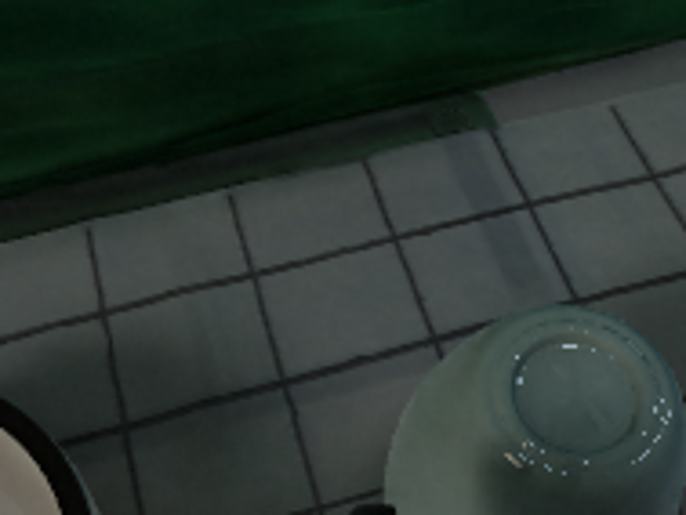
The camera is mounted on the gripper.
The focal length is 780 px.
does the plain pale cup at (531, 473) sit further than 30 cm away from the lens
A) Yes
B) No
B) No
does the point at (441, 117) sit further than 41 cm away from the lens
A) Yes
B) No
B) No
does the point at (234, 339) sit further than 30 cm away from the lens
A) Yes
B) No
B) No
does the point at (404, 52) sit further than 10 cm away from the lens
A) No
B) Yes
B) Yes
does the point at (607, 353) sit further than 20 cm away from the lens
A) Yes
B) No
B) No
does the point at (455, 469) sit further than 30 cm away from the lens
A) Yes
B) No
B) No
